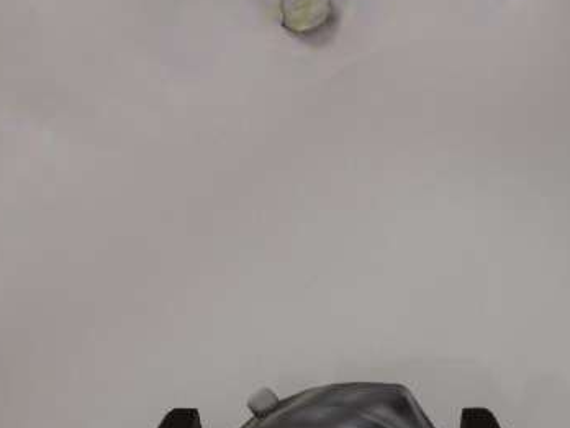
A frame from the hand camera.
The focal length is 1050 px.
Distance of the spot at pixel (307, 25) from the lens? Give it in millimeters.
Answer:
121 millimeters
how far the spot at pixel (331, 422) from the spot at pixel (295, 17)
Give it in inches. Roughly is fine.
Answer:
2 inches
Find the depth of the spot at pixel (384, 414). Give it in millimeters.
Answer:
118 millimeters
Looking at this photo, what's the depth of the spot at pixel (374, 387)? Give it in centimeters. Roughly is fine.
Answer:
12 centimeters
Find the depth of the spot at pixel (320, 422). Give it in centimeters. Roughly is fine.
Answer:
12 centimeters
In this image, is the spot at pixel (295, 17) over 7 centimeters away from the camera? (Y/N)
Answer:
Y
